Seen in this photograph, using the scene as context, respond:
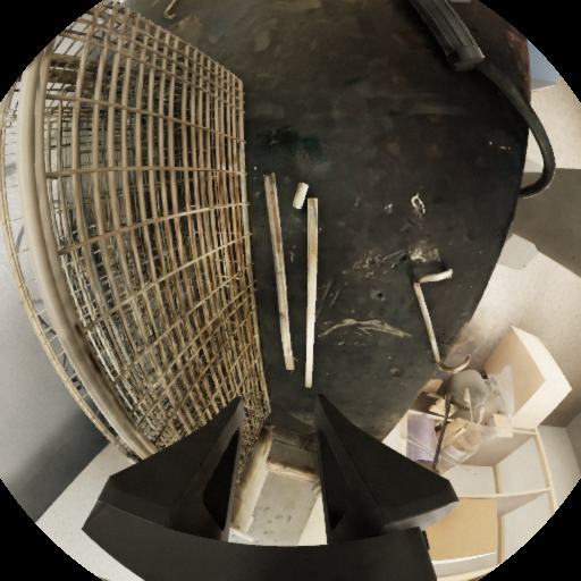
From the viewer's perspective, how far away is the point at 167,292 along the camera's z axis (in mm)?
103

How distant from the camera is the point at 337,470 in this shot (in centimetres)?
7.6

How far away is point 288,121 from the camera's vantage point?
13.8 cm

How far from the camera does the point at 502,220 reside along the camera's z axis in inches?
4.49

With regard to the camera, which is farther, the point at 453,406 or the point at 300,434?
the point at 453,406

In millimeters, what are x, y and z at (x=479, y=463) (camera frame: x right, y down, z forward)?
(1335, 1223, 978)

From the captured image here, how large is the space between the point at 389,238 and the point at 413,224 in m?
0.020

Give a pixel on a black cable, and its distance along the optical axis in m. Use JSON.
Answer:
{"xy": [527, 192], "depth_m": 0.123}

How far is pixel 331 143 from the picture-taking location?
5.37 inches

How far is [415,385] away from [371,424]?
0.081 metres

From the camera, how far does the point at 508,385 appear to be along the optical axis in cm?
91.6

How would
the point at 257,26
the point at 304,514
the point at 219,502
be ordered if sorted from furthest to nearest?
the point at 304,514, the point at 257,26, the point at 219,502

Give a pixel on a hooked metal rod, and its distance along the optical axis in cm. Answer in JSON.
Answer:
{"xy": [415, 285], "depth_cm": 15.1}

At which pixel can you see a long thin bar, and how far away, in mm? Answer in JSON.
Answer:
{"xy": [277, 254], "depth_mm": 180}

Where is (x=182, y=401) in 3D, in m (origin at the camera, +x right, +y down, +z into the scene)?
(-0.059, 0.060, 0.111)

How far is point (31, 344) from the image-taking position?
27.2cm

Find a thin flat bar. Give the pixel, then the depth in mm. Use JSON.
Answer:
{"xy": [312, 215], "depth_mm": 157}

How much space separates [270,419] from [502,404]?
1519 millimetres

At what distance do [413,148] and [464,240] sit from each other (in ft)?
0.232

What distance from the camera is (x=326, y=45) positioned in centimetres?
10.2

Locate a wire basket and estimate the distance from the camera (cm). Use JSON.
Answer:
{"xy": [72, 328], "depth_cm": 5.1}

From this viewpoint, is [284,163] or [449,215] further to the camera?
[284,163]
